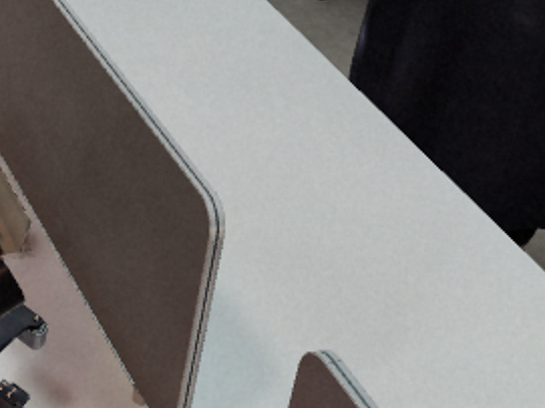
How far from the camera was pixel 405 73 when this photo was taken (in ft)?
8.48

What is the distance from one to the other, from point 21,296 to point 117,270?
0.25 metres

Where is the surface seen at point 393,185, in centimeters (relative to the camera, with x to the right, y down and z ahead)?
(19.8, -3.0, 201.7)

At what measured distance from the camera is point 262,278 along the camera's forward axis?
5.702 ft

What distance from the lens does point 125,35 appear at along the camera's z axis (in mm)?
2300

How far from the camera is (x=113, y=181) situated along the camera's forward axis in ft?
4.80

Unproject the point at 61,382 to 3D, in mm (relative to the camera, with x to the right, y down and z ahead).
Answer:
(-252, 214, 1488)

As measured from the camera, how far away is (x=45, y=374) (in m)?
1.50

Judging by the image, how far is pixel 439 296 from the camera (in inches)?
69.99

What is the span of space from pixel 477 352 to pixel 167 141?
59.2cm

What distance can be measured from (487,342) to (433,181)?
41.7cm

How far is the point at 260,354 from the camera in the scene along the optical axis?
1597mm

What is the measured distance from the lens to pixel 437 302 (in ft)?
5.79

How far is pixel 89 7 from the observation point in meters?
2.37

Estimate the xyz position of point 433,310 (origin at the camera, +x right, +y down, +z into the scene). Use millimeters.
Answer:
(229, 152, 1746)
